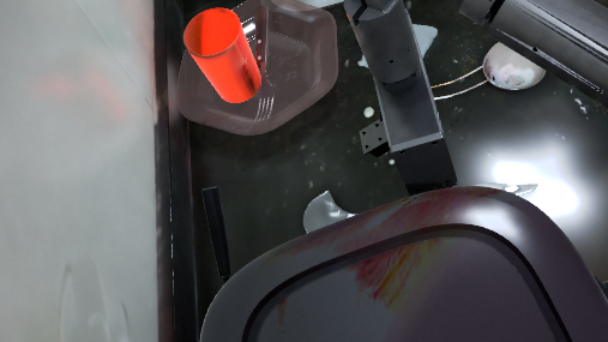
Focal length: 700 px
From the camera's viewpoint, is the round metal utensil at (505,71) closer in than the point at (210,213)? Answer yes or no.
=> No.
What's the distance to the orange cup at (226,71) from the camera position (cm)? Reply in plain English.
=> The camera's distance to the orange cup at (226,71) comes out to 87.0 centimetres.
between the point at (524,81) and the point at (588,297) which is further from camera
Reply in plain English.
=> Measured from the camera, the farther of the point at (524,81) and the point at (588,297) is the point at (524,81).
